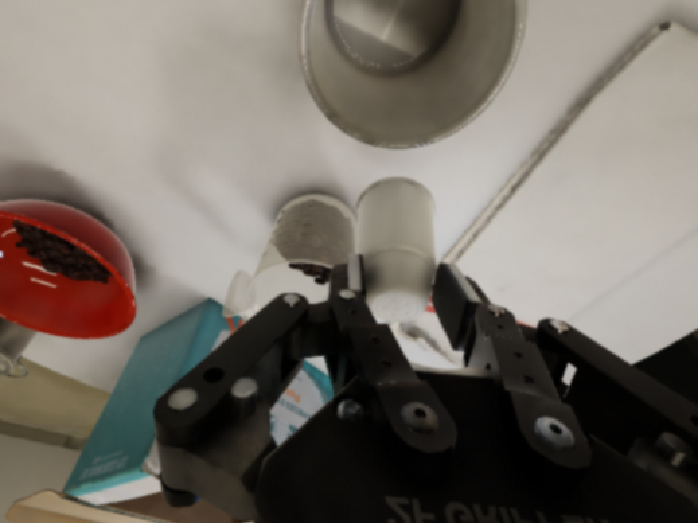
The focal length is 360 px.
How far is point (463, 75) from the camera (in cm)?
16.9
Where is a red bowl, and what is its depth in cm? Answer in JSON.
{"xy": [41, 305], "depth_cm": 36.3}
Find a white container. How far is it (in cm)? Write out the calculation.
Pixel: (392, 217)
Endpoints: (356, 250), (435, 249)
Apparent span = sqrt((435 - 356)^2 + (250 - 249)^2) = 79 px
Physical span: about 3.7 cm
Depth = focal length * physical span / apparent span = 360 * 3.7 / 79 = 16.9 cm
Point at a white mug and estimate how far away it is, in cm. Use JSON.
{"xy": [397, 2], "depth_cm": 20.0}
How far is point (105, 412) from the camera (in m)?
0.390
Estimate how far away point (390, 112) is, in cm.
18.1
